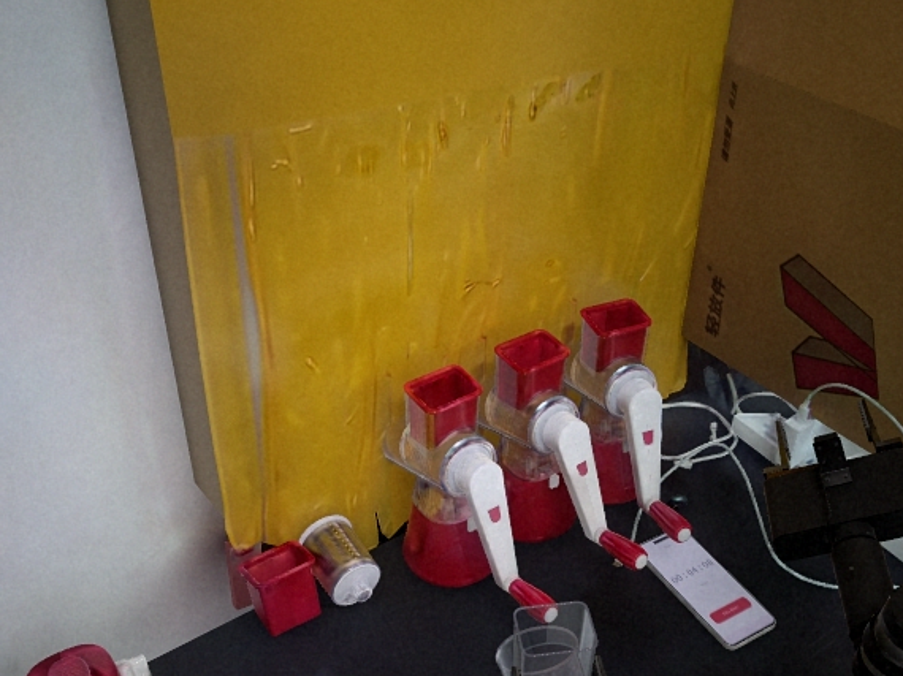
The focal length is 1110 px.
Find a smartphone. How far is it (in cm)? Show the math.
Position in the image: (694, 577)
Opposite edges: (654, 537), (755, 638)
Size in the image = sqrt((755 - 654)**2 + (638 - 537)**2) = 143 px
Physical size ~ 16.8 cm
Depth = focal length * physical size / size in the image = 1110 * 16.8 / 143 = 130.4 cm
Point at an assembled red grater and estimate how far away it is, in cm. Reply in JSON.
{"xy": [542, 488], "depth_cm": 125.9}
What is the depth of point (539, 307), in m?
1.275
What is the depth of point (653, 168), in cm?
126.8
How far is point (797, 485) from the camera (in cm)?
110.4
